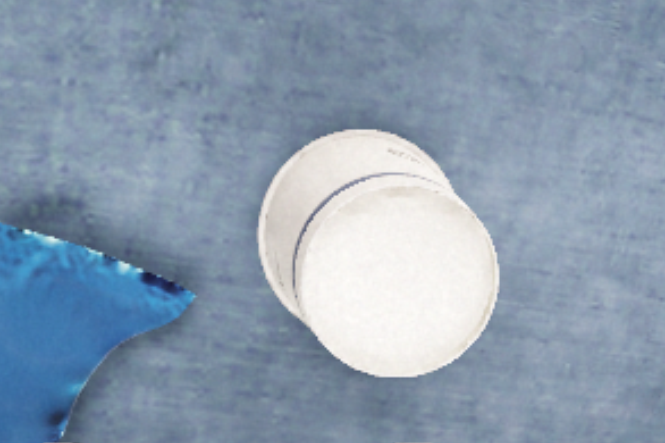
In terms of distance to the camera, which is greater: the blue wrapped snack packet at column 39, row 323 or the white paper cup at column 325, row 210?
the blue wrapped snack packet
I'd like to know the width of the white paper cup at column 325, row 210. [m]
0.053 meters
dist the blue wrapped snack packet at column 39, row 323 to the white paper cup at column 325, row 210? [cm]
11.8 centimeters
